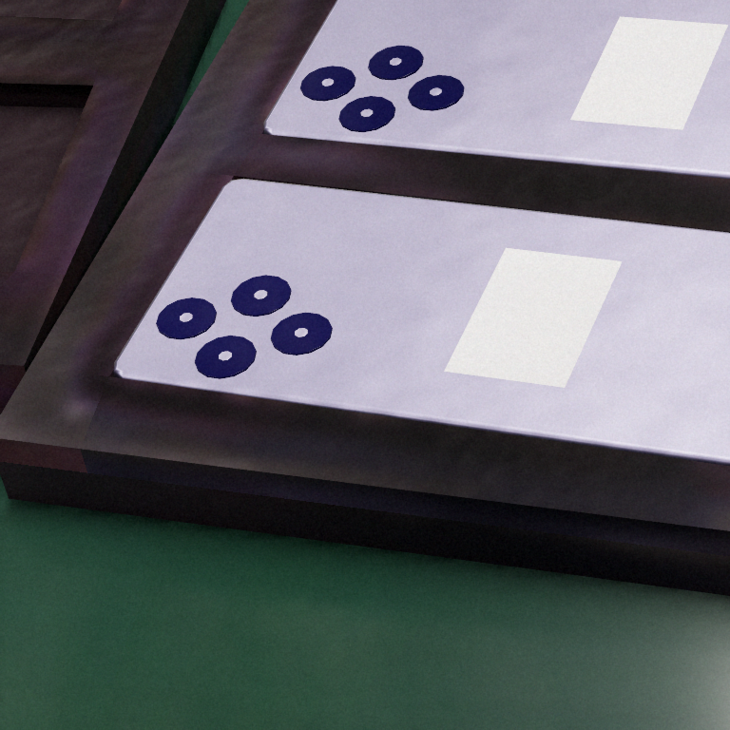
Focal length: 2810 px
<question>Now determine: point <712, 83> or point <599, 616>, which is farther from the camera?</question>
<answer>Point <712, 83>.</answer>
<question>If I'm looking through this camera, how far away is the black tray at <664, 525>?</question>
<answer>Its depth is about 59.4 cm.</answer>
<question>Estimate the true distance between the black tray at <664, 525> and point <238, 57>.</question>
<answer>I'd say 21.5 cm.</answer>
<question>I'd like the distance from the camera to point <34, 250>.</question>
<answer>About 69.9 cm.</answer>
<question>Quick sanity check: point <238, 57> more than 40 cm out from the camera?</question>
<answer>Yes.</answer>
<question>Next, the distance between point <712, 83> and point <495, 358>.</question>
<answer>Around 11.0 cm, point to point.</answer>
